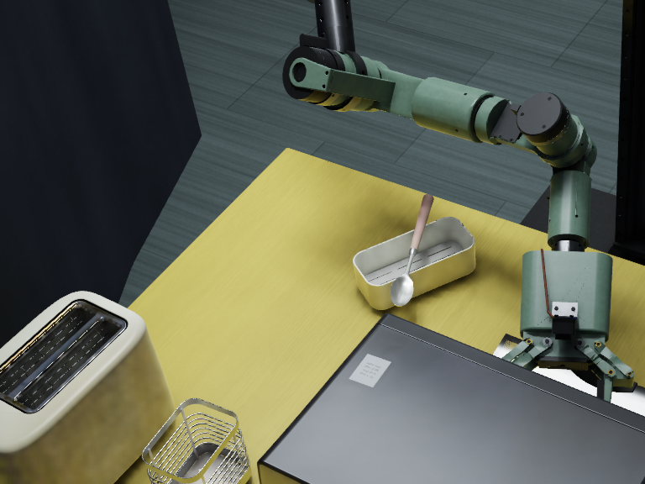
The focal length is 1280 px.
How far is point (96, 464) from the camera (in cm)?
141.9
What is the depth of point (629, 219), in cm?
215.8
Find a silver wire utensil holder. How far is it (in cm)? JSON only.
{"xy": [203, 470], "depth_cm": 135.5}
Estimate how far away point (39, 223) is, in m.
2.366
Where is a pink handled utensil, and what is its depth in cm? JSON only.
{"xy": [399, 291], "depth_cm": 160.2}
